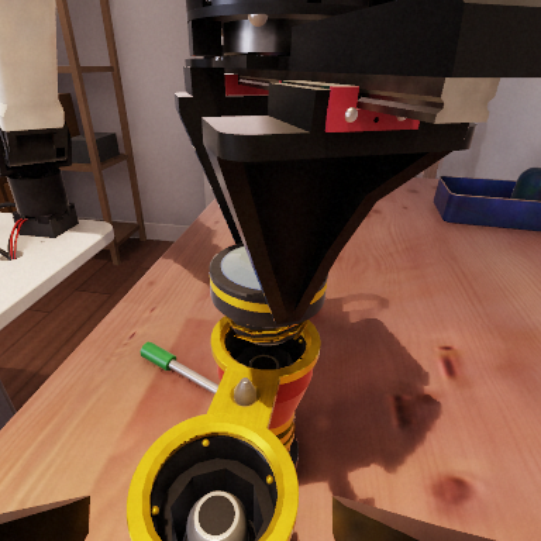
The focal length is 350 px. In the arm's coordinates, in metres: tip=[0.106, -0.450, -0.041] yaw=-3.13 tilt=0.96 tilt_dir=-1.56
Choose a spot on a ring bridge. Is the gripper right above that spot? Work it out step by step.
Ring bridge: pixel (140, 503)
Spot straight below the gripper: below the picture
Gap right in the picture ≈ -0.022 m
Gap up in the picture ≈ 0.004 m
Picture right, in the arm's axes = (cos(yaw), sin(yaw)) = (cos(-3.13), sin(-3.13)) = (-1.000, -0.012)
Picture up, in the arm's axes = (-sin(yaw), cos(yaw)) = (0.012, -1.000)
Move = gap right × picture right + gap up × picture up = -0.022 × (-1.000, -0.012) + 0.004 × (0.012, -1.000) = (0.022, -0.004) m
Goal = tip + move = (0.106, -0.450) + (0.022, -0.004) = (0.128, -0.454) m
Distance to move = √(0.022² + (-0.004)²) = 0.022 m
Lined up (within 0.02 m)? 0.022 ≥ 0.02, so no
